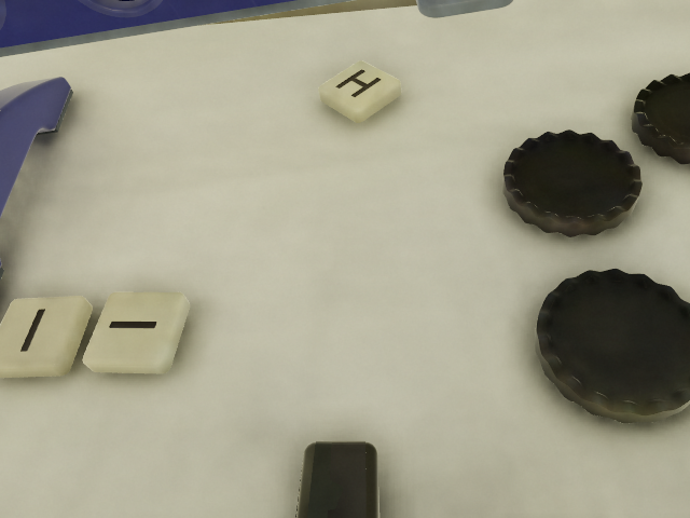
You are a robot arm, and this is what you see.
(1) which of the point at (477,451) and the letter tile located at (53,331) does the camera see from farther away
1) the letter tile located at (53,331)
2) the point at (477,451)
Solution: 1
(2) Give me the range from the camera to the black disc located at (564,195).
1) 258 millimetres
2) 37 millimetres
3) 135 millimetres
4) 71 millimetres
Solution: 3
(3) Depth estimate for the point at (540,417), please.
1) 109 millimetres
2) 56 millimetres
3) 29 millimetres
Solution: 1
(4) Estimate how far the black disc located at (564,195) lies from the point at (244,436) in the physical scene.
1) 92 millimetres
2) 170 millimetres
Solution: 1
